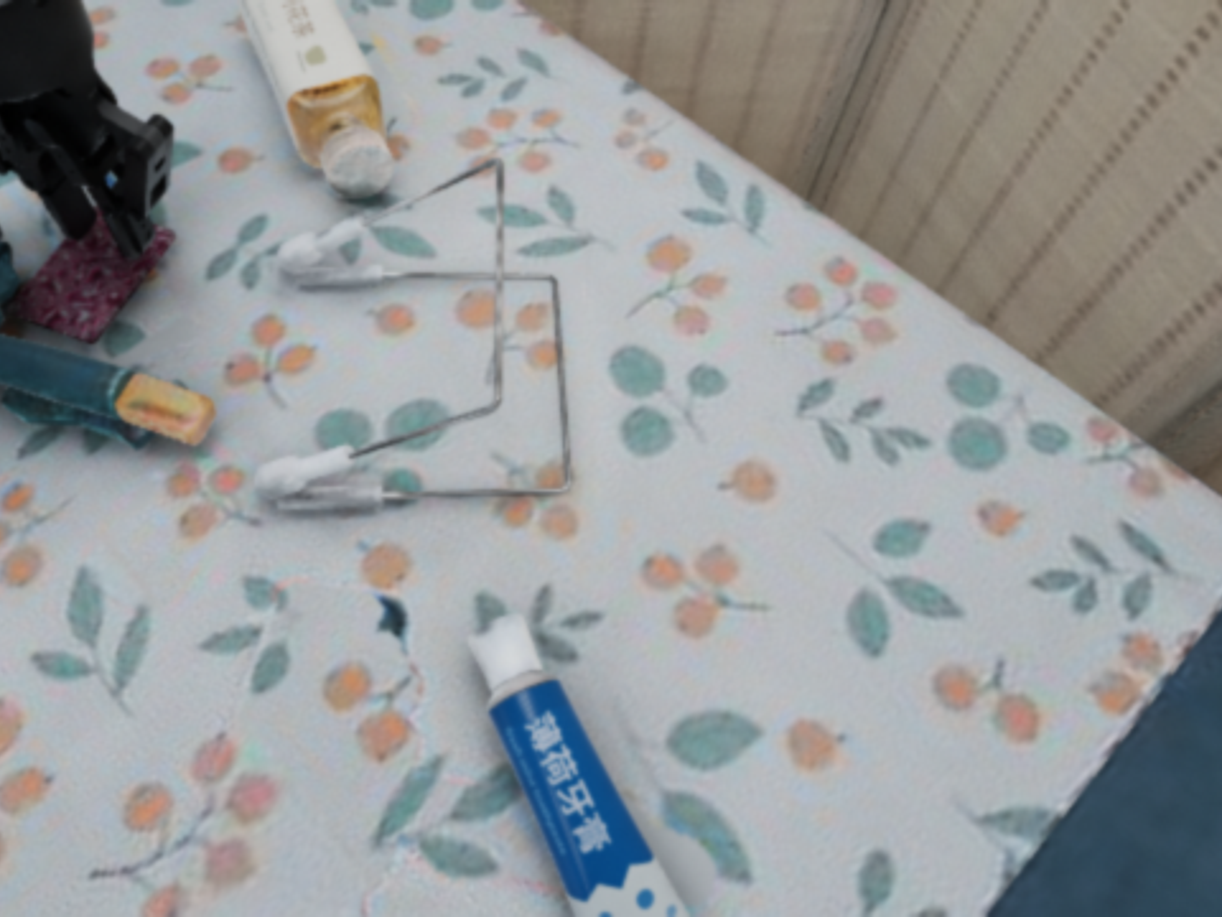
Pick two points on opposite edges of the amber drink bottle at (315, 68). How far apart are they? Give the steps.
Real size ≈ 5.8 cm
Opposite edges: (272, 87), (361, 50)
Size in the image = sqrt((361 - 272)^2 + (87 - 50)^2) = 96 px
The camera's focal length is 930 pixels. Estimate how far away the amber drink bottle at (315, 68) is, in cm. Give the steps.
Depth = focal length * real size / size in the image = 930 * 5.8 / 96 = 56.2 cm
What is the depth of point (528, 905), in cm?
38.9
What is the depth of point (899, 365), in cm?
52.6
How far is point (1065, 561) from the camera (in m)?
0.470
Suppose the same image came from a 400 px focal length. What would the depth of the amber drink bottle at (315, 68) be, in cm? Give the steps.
Depth = focal length * real size / size in the image = 400 * 5.8 / 96 = 24.2 cm
